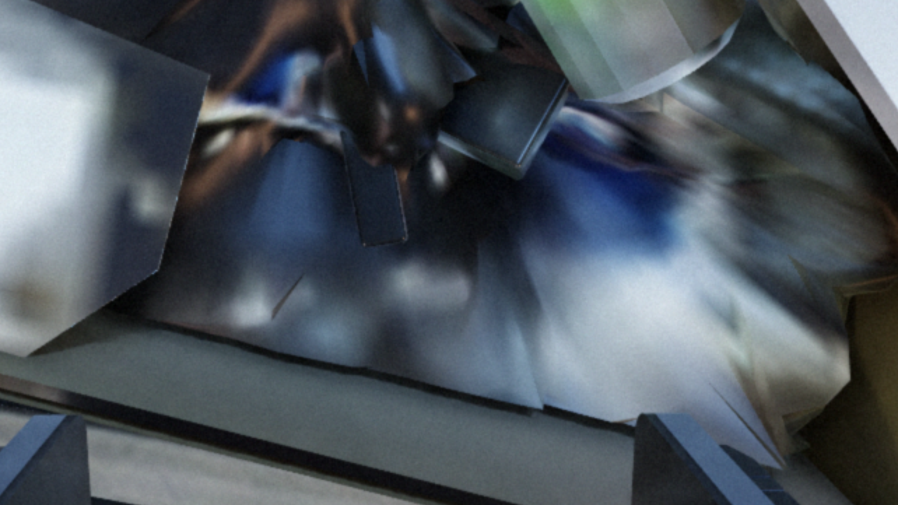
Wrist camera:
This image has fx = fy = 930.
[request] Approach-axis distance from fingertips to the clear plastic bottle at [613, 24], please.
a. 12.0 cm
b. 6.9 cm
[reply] a
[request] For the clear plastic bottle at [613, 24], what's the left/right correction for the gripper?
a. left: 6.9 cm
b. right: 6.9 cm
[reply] b
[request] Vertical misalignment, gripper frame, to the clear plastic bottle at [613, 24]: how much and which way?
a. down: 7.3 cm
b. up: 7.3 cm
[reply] b
